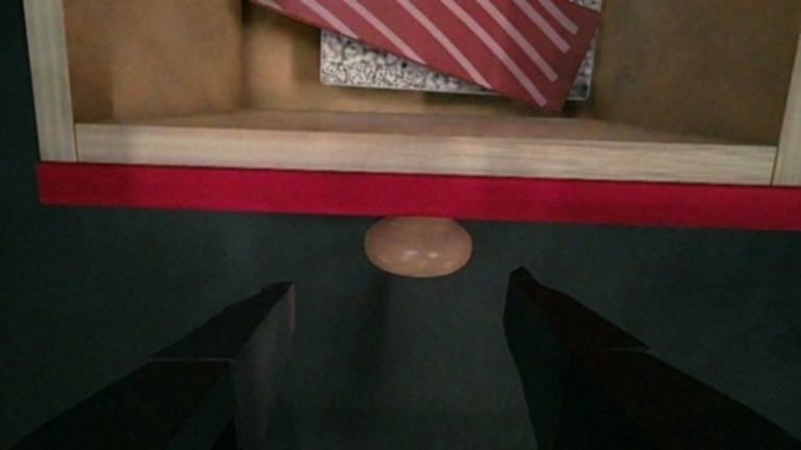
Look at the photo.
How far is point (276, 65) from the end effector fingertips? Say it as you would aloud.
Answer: seventy-four millimetres
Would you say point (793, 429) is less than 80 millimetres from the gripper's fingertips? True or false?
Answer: false
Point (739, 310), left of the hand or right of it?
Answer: right
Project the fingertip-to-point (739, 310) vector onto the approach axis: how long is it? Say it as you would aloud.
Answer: thirty-seven millimetres
